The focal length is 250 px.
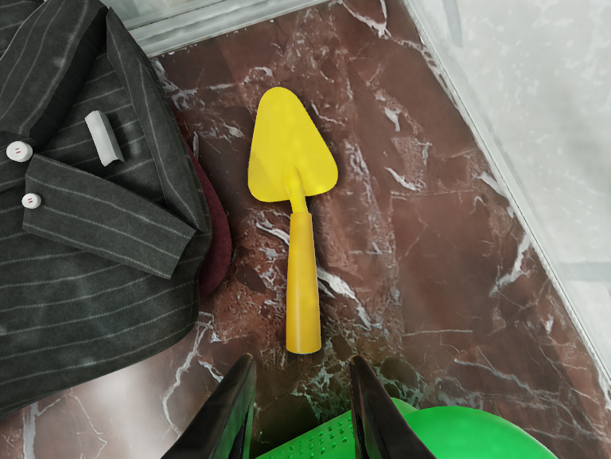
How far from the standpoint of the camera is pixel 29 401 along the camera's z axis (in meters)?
0.138

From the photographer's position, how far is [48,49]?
14.7 centimetres

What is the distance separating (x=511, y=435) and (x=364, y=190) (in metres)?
0.168

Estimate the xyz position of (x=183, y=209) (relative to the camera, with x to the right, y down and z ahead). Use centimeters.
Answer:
(-6.7, -1.1, 14.0)

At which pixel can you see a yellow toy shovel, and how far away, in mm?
(304,169), 208 mm

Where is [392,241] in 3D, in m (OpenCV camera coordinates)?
(0.074, 0.010, 0.216)

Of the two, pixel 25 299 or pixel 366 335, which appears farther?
pixel 366 335

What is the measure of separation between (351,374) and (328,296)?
12.1 cm

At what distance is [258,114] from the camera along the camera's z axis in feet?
0.672

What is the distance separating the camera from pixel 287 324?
0.601 ft

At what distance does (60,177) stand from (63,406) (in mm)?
165

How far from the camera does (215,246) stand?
183mm

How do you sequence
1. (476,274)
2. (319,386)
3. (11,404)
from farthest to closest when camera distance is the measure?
(476,274) > (319,386) > (11,404)

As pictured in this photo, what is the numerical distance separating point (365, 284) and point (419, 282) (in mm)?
47

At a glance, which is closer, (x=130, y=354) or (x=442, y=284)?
(x=130, y=354)

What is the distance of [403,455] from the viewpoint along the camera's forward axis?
0.053 meters

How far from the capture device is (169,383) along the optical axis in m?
0.188

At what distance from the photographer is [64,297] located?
13.9 centimetres
